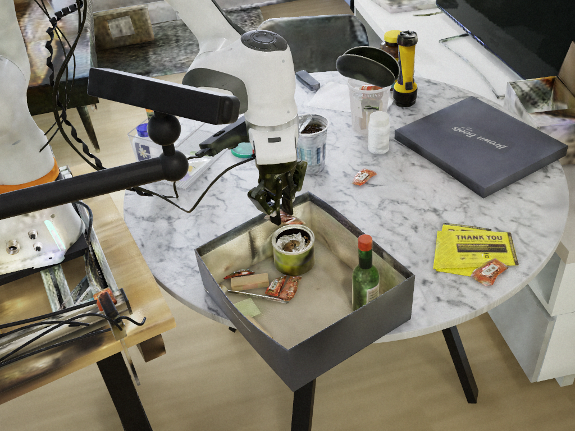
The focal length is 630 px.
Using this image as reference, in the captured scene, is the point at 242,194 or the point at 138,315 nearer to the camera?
the point at 138,315

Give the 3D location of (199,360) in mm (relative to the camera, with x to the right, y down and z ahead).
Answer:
(-289, 473, 2051)

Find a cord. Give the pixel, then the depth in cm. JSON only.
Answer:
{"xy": [105, 316], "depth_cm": 101.2}

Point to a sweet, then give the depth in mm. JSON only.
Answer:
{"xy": [496, 267], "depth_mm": 1230}

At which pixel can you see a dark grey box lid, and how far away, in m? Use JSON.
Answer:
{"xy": [489, 153], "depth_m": 1.494}

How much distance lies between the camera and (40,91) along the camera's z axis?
276.3 centimetres

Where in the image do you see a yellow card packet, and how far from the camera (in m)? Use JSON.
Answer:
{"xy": [451, 253], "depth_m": 1.276}

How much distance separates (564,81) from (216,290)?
4.012 feet

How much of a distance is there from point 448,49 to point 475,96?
606 millimetres

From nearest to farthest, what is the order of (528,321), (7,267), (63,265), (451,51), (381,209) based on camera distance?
(7,267) < (63,265) < (381,209) < (528,321) < (451,51)

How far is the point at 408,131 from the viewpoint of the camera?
1.596 metres

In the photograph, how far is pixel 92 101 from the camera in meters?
2.855

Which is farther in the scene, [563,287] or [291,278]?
[563,287]

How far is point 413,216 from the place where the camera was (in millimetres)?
1382

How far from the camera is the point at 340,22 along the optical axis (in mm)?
2165

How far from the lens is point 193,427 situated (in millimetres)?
1861

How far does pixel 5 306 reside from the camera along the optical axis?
118.5 centimetres

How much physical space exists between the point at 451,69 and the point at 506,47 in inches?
7.65

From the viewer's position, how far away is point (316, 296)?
1214 millimetres

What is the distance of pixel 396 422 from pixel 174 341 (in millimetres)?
780

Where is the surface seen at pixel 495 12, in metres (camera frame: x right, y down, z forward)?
(0.697, -0.680, 2.103)
